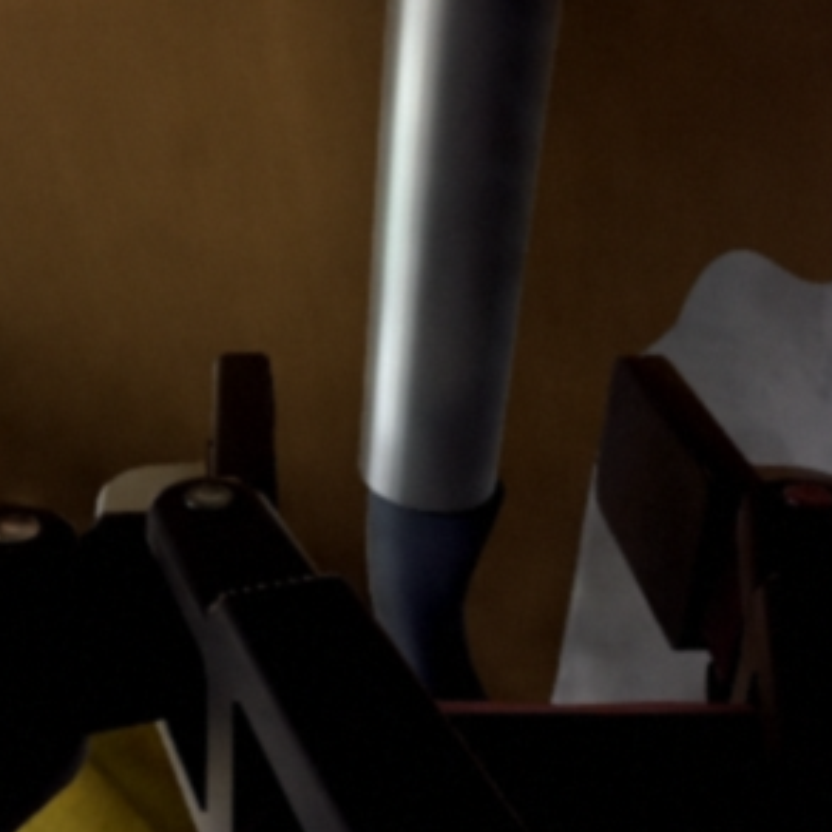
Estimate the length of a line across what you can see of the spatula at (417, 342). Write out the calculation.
Physical size: about 2.2 cm
Edge pixels: (366, 338), (513, 350)
Size in pixels = sqrt((513 - 366)^2 + (350 - 338)^2) = 147 px
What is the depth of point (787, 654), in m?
0.099
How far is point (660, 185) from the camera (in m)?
0.208
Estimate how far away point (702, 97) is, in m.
0.198
